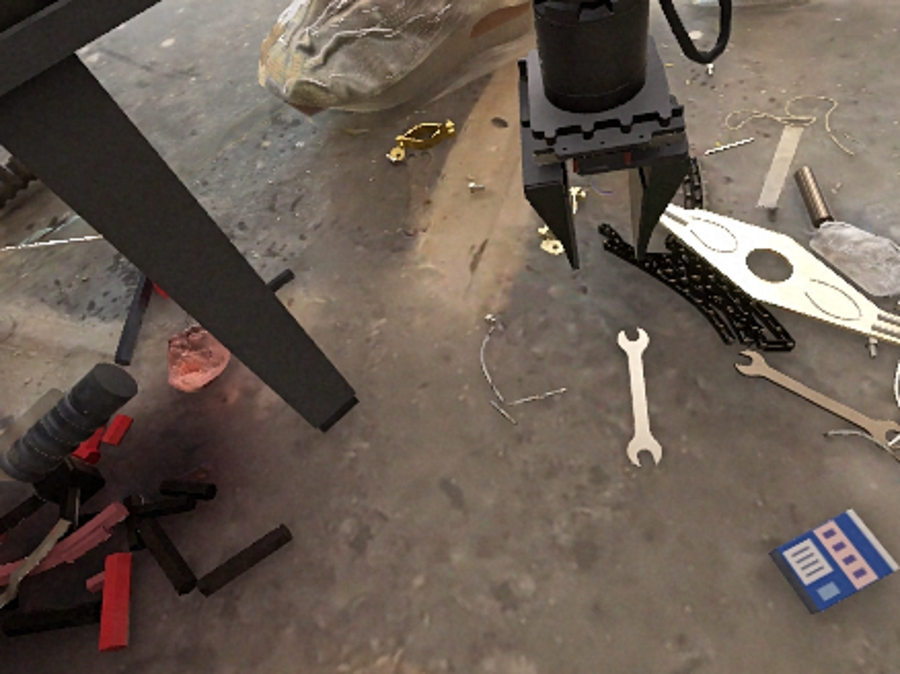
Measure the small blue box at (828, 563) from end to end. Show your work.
Actual size ≈ 5.8 cm
Edge pixels: (789, 585), (875, 538)
Size in the image = √((875 - 789)² + (585 - 538)²) = 98 px
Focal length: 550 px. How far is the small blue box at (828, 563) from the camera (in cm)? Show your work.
Distance from the camera = focal length × actual size / size in the image = 550 × 5.8 / 98 = 32.6 cm
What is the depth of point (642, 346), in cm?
44.2
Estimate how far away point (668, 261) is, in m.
0.473
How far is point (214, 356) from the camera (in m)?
0.486
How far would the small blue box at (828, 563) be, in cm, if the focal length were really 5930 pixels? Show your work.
Distance from the camera = focal length × actual size / size in the image = 5930 × 5.8 / 98 = 351.0 cm
